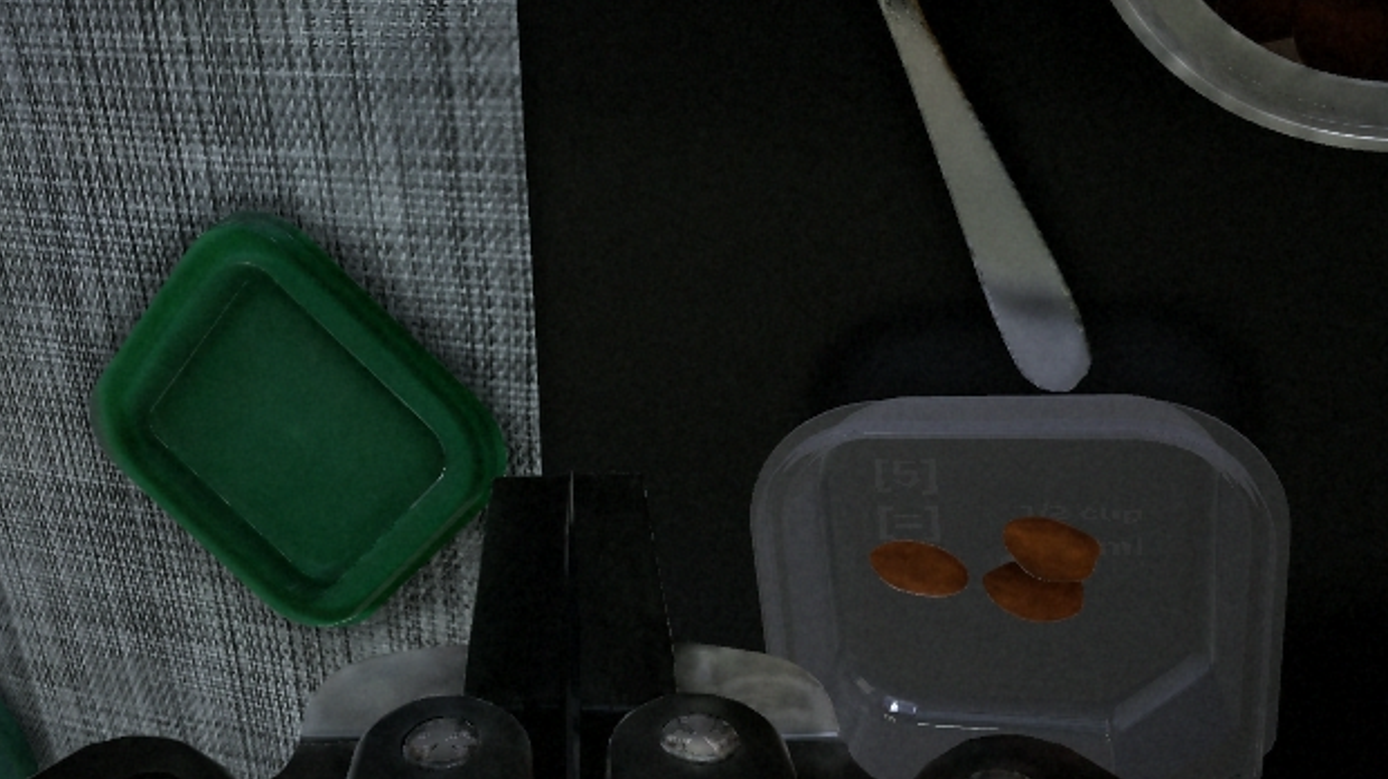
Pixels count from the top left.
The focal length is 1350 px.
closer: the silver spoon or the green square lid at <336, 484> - the silver spoon
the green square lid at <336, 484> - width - 8.8 cm
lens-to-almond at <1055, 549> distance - 26.0 cm
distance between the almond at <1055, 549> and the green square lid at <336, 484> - 16.1 cm
